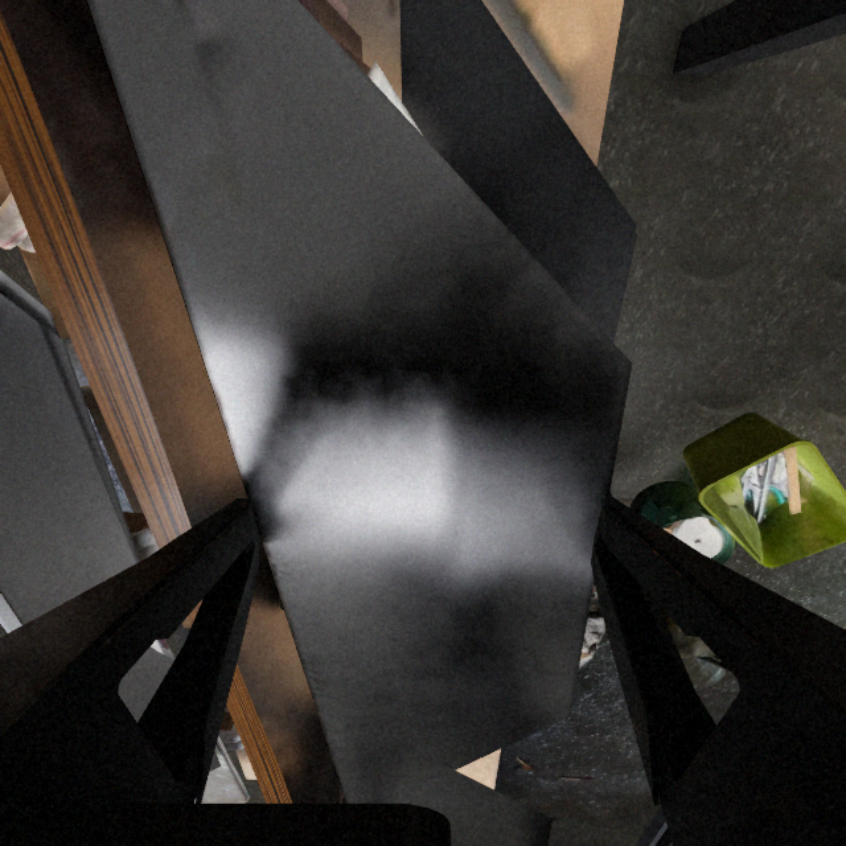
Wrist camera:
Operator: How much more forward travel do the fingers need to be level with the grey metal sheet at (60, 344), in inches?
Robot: 3.1 inches
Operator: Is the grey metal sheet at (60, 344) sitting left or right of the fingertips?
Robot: Left
